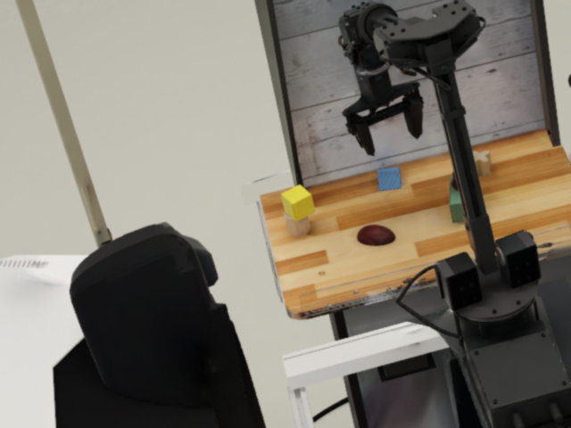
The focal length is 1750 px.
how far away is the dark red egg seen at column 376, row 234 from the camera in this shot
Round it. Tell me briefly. That's 217cm.
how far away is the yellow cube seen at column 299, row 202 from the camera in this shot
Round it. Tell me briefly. That's 218cm.
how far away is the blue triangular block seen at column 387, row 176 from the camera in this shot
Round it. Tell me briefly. That's 226cm.
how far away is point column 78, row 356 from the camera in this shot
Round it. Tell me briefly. That's 219cm.
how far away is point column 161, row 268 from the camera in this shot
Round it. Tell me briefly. That's 204cm.
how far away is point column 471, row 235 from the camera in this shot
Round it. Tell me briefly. That's 186cm.
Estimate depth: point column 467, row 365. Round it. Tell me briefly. It's roughly 192cm from the lens.
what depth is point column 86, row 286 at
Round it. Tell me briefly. 211cm.
